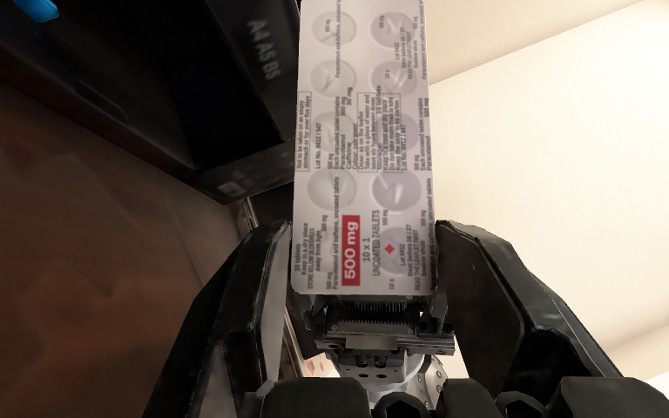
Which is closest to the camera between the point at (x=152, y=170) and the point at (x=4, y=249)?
The nearer one is the point at (x=4, y=249).
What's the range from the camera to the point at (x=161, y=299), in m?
0.206 metres or so.
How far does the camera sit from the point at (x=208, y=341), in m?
Roughly 0.054 metres from the viewpoint.
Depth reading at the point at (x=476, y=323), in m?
About 0.078 metres from the camera.
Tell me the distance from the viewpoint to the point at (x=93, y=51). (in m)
The depth is 0.210 metres.
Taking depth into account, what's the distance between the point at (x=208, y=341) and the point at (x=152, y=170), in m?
Somewhere around 0.240 metres.
